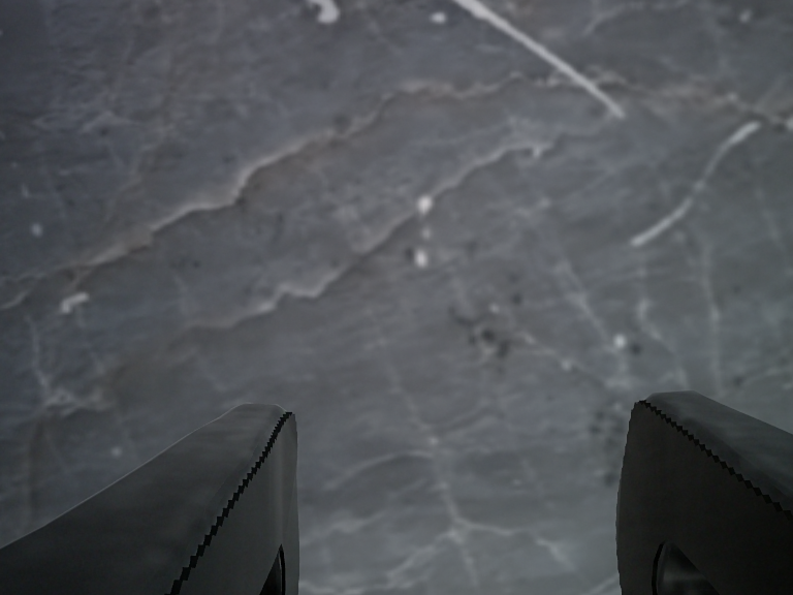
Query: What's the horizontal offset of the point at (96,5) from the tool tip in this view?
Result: 2.3 in to the left
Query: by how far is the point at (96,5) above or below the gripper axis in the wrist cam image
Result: 0.7 in up
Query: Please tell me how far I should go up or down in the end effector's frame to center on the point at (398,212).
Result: 0.5 in down
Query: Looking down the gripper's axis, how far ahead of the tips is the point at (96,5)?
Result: about 4.3 in
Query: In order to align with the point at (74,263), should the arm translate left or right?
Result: left
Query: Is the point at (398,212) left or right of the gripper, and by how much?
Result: 0.2 in to the left
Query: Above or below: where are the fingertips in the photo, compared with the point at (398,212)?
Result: below
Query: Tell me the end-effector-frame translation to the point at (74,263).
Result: 2.4 in to the left, then 0.8 in down, then 3.2 in forward
